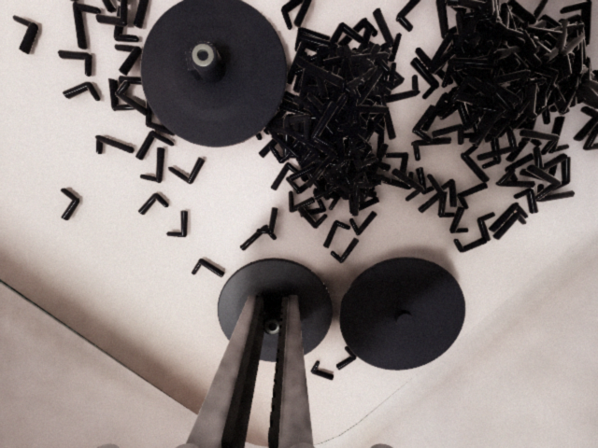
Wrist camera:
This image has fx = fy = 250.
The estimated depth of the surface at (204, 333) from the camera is 14.3cm.
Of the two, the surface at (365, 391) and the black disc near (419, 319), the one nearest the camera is the black disc near (419, 319).
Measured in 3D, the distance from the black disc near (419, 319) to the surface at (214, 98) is 14.3cm.
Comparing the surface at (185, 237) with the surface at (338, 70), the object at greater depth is the surface at (185, 237).
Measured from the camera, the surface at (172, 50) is 10.5cm away.
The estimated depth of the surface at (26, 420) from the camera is 11.2cm.
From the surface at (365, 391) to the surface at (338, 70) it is 17.7cm.
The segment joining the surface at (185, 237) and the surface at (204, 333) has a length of 5.8cm.
